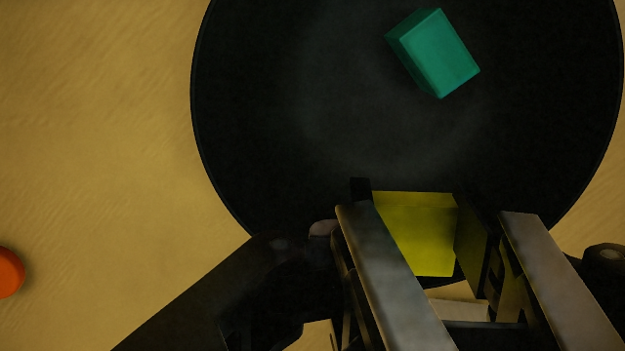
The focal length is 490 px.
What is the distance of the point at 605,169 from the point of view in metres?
0.276

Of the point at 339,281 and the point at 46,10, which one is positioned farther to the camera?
the point at 46,10

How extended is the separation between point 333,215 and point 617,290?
0.518 ft

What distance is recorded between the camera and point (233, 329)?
10.0 centimetres

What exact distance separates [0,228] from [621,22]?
0.367 m

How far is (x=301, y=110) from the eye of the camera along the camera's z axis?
0.261 m

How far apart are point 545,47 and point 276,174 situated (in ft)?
0.458

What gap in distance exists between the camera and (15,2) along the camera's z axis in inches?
9.94

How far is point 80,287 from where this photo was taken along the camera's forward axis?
31.7 centimetres

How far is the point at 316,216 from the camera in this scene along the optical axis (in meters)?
0.256

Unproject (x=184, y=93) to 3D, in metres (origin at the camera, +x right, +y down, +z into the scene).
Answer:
(-0.070, -0.045, 0.267)

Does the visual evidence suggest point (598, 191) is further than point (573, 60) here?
Yes

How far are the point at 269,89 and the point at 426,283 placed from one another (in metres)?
0.122

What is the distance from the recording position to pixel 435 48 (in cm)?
21.7

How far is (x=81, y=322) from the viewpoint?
1.076ft

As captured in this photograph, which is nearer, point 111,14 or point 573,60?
point 573,60

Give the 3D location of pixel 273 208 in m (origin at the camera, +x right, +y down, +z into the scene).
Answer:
(-0.019, 0.016, 0.241)
